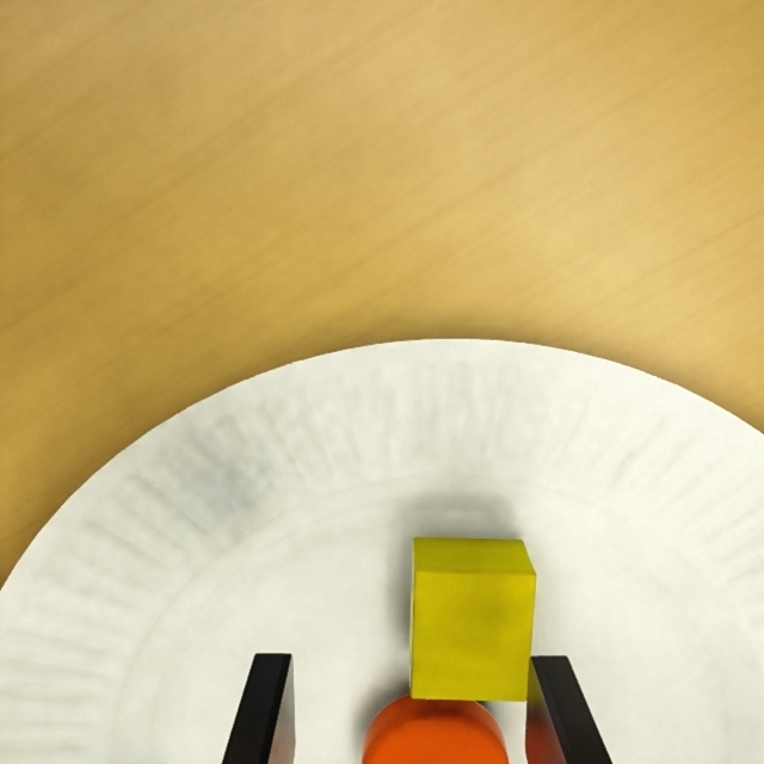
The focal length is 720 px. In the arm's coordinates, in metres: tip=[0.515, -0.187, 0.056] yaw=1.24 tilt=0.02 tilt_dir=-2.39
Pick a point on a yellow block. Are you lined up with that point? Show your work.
Yellow block: pixel (490, 591)
Spot straight below the gripper: (406, 585)
Offset right in the picture ≈ 0.018 m
Offset up in the picture ≈ 0.009 m
Picture right, in the arm's axes = (cos(yaw), sin(yaw)) = (cos(1.24), sin(1.24)) = (0.325, 0.946)
Picture up, in the arm's axes = (-sin(yaw), cos(yaw)) = (-0.946, 0.325)
Move = offset right × picture right + offset up × picture up = 0.018 × (0.325, 0.946) + 0.009 × (-0.946, 0.325) = (-0.003, 0.020) m
New position = tip + move = (0.515, -0.187) + (-0.003, 0.020) = (0.512, -0.167) m
Length of the move = √((-0.003)² + 0.020²) = 0.02022 m
Lined up (within 0.02 m)? 0.02022 ≥ 0.02, so no
